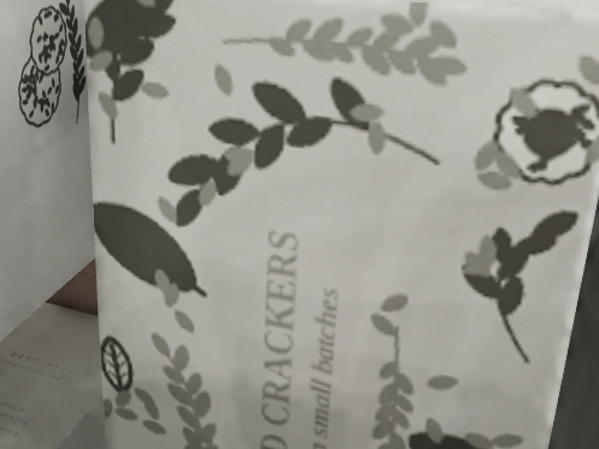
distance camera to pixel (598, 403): 0.401 m
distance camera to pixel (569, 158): 0.096 m
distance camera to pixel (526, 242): 0.101 m
